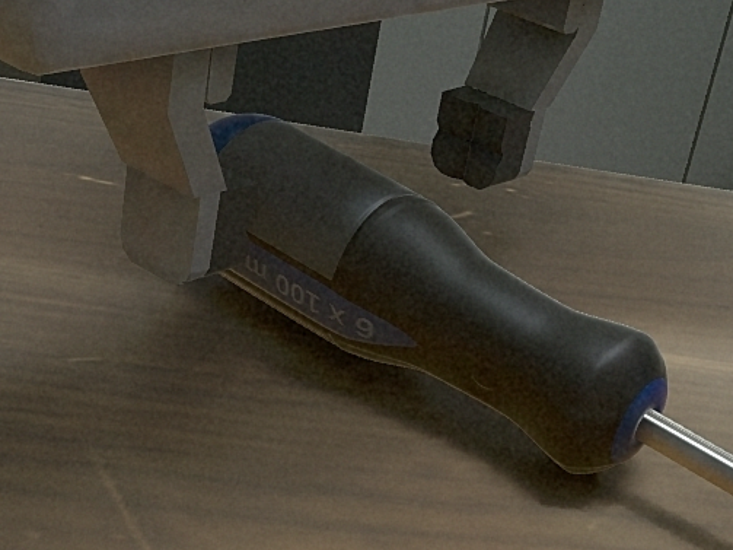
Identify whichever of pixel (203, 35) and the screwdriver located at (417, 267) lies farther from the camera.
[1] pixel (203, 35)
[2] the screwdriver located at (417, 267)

2

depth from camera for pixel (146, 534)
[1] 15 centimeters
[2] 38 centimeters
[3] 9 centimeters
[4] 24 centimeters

4

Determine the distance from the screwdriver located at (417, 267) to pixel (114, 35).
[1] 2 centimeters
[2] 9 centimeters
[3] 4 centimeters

2

